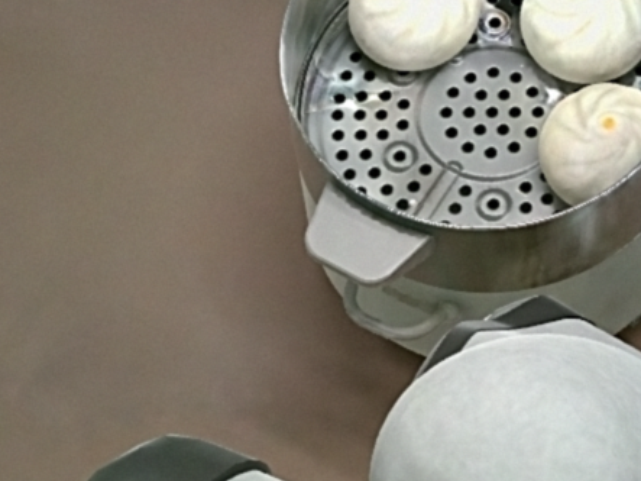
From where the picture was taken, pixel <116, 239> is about 1.53 meters away.
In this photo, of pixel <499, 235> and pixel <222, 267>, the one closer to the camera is pixel <499, 235>.
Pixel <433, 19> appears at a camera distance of 1.38 meters.
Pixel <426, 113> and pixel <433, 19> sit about 0.06 meters from each other.
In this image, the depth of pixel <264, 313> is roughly 1.50 meters.
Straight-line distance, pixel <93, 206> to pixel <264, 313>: 0.14 meters.
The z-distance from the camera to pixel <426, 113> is 1.40 meters.
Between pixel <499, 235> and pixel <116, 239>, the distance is 0.34 meters.
